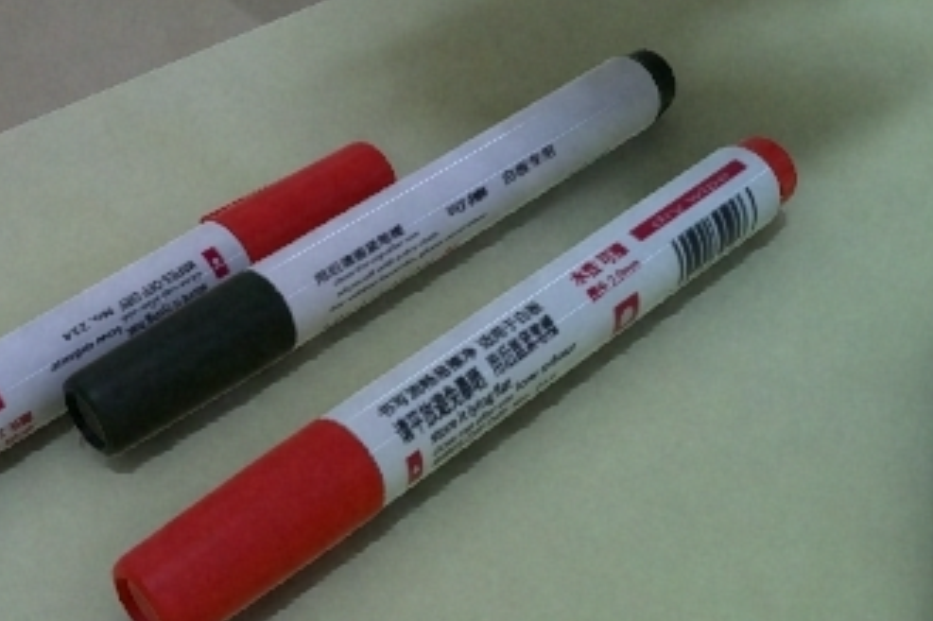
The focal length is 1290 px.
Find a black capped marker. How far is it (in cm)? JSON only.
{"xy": [523, 165], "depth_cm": 23.3}
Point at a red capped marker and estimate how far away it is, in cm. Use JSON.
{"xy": [602, 267], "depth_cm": 20.0}
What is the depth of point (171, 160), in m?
0.278
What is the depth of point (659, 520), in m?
0.178
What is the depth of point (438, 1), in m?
0.325
